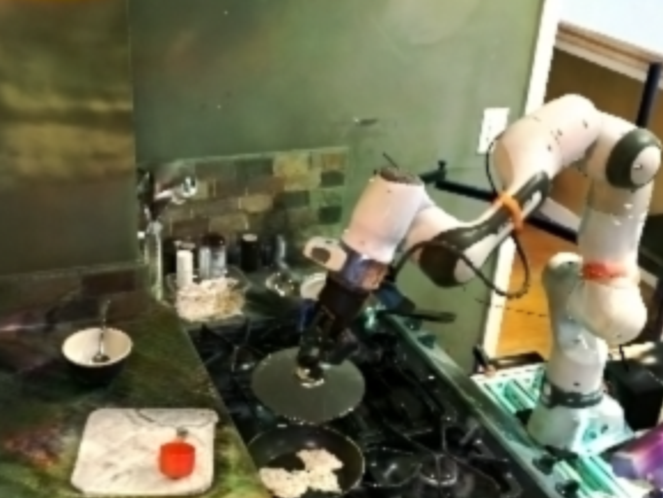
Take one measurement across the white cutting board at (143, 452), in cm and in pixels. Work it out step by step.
Physical span ≈ 20.2 cm
Edge pixels: (78, 452), (213, 452)
Span in the image = 213 - 78 = 135 px
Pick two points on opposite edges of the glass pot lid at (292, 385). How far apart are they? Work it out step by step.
Physical span ≈ 19.1 cm
Edge pixels: (250, 385), (364, 385)
Span in the image = 364 - 250 = 114 px
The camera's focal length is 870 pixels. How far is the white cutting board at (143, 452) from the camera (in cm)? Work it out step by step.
Depth = focal length · physical span / span in the image = 870 · 20.2 / 135 = 130.2 cm
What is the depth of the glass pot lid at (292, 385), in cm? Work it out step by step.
Depth = focal length · physical span / span in the image = 870 · 19.1 / 114 = 145.8 cm
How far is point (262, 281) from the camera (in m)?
2.202
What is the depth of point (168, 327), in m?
1.649
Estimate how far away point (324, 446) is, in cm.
151.4
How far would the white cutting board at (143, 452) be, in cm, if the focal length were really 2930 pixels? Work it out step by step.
Depth = focal length · physical span / span in the image = 2930 · 20.2 / 135 = 438.4 cm
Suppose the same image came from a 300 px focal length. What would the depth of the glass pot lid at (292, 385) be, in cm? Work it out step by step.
Depth = focal length · physical span / span in the image = 300 · 19.1 / 114 = 50.3 cm
